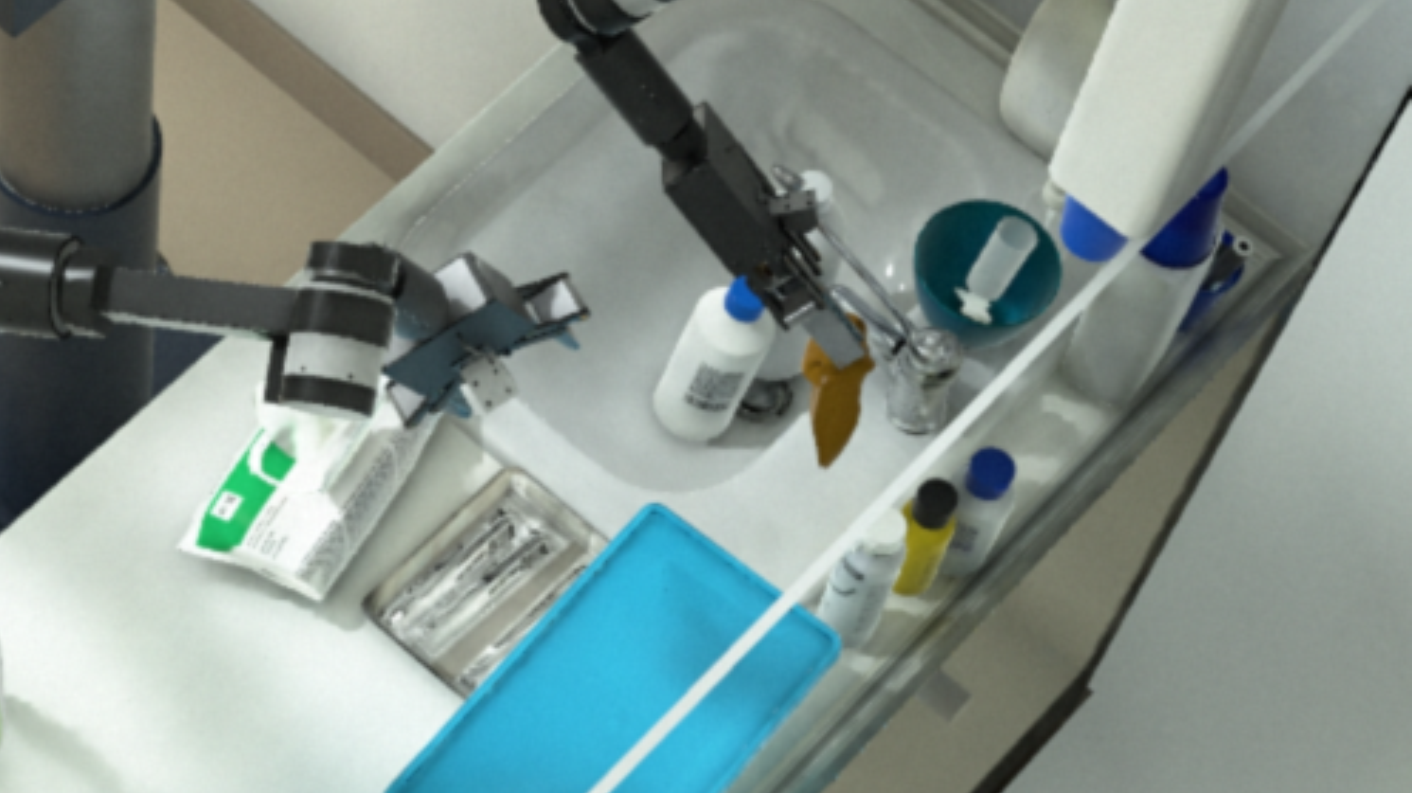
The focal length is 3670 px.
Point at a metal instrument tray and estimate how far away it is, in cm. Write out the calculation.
Location: (563, 524)
Endpoints: (411, 653), (556, 495)
Apparent size = √((556 - 411)² + (653 - 495)²) = 214 px
Actual size ≈ 18.1 cm
Distance = focal length × actual size / apparent size = 3670 × 18.1 / 214 = 310.4 cm
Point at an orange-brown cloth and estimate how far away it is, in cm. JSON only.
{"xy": [833, 390], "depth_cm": 278.3}
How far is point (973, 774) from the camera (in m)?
3.76
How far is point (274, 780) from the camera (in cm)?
283.9
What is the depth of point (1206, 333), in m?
3.12
